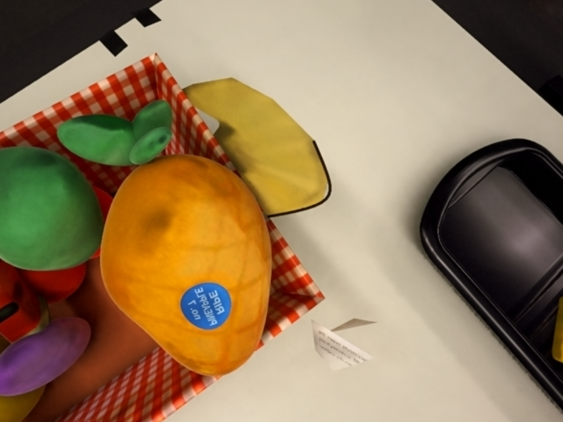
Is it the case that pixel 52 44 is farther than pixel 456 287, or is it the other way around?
pixel 52 44

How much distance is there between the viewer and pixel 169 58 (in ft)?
0.95

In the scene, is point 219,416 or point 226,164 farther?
point 219,416

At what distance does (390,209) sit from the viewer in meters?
0.30

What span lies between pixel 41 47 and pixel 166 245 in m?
1.38

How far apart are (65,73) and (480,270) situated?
0.42 m

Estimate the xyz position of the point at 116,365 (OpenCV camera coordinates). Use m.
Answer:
(-0.128, 0.118, 0.226)

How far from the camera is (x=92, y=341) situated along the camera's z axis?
0.23 m

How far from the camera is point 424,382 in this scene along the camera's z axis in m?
0.27

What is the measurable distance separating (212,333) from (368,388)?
0.19 m

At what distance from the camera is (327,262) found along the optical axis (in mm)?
278

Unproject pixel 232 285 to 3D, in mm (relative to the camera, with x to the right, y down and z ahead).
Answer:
(-22, 31, 129)

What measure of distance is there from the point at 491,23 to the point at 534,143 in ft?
4.83

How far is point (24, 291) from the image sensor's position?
0.18 m

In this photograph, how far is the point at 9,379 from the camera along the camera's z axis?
15.4 cm

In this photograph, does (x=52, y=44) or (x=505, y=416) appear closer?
(x=505, y=416)

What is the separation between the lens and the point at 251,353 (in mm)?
148
